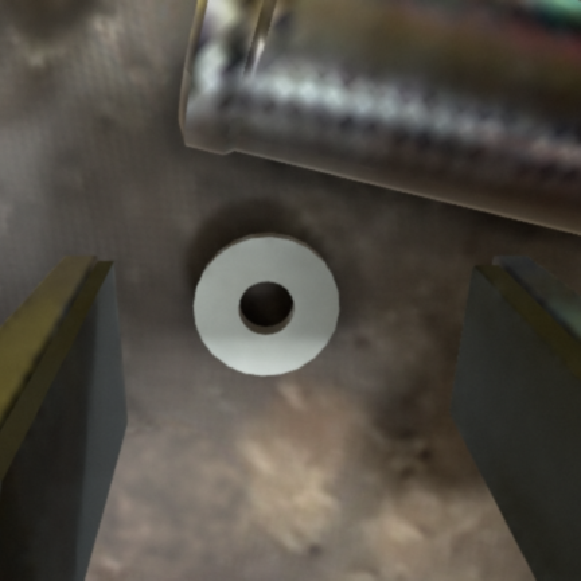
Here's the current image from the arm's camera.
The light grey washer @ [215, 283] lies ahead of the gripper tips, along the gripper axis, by 3 centimeters.
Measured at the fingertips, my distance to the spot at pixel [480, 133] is 4 centimeters.
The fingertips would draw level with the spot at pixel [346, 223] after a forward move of 4 centimeters.
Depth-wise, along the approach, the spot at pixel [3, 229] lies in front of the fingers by 4 centimeters.
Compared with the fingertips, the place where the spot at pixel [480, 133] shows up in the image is higher.
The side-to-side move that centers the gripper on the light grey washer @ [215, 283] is 1 centimeter left.
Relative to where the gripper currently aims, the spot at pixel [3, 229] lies 5 centimeters left and 0 centimeters up.
